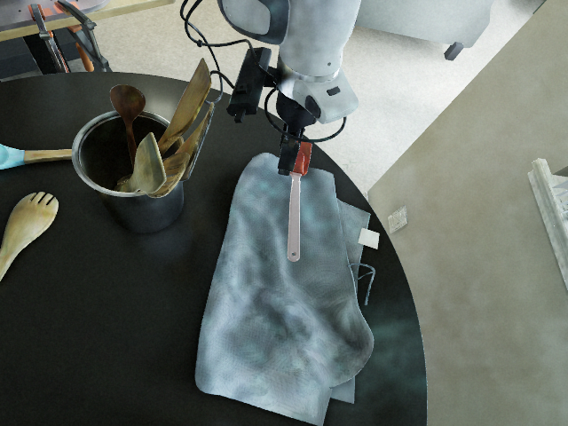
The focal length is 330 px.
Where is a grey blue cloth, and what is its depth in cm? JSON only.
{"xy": [306, 322], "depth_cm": 55.2}
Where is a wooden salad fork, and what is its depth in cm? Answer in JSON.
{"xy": [28, 222], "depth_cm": 53.6}
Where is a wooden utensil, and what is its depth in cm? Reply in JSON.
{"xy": [174, 131], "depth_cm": 46.4}
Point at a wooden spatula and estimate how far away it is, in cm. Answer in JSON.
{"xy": [151, 171], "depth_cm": 36.8}
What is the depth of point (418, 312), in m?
1.08
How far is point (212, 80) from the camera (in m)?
1.74
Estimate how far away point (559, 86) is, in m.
0.70
